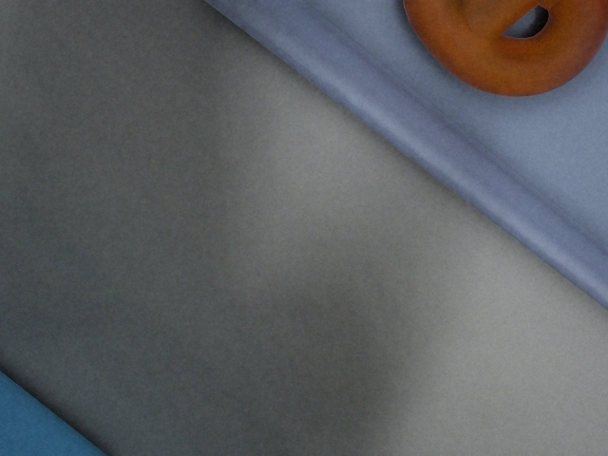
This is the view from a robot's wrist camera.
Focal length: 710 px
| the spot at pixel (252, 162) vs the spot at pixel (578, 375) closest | the spot at pixel (252, 162) |
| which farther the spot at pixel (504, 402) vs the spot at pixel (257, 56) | the spot at pixel (504, 402) |
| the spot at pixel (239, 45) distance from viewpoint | 0.136 m |
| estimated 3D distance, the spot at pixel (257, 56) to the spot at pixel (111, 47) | 0.028 m |
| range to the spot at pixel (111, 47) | 0.136 m |
